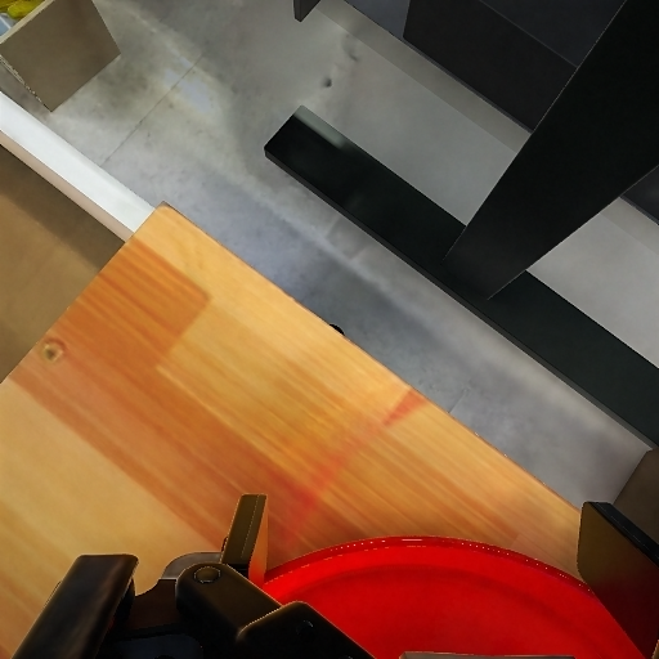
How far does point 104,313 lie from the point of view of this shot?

about 18.2 cm

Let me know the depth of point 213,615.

about 9.4 cm

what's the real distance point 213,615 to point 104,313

about 11.7 cm

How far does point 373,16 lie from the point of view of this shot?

about 84.5 cm

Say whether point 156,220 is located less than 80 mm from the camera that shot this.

no

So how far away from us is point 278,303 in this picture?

about 18.3 cm

